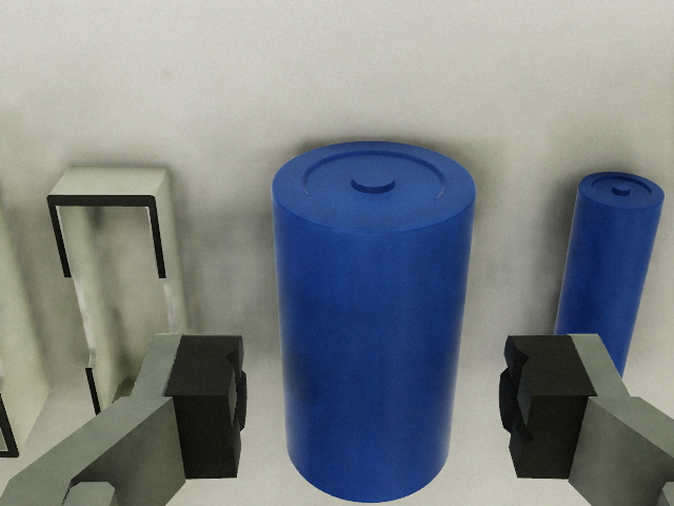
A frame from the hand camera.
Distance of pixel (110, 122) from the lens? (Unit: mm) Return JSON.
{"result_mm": 128}
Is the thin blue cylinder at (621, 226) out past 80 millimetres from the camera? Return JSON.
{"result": true}
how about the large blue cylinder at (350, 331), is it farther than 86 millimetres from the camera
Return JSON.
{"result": true}
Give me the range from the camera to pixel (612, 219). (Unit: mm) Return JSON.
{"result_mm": 123}
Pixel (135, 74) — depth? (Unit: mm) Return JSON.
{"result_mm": 124}
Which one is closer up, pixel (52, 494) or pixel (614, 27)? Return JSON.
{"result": "pixel (52, 494)"}
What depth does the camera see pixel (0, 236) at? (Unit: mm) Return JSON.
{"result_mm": 135}
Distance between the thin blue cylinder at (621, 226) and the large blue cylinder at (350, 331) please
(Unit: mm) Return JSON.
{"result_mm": 51}
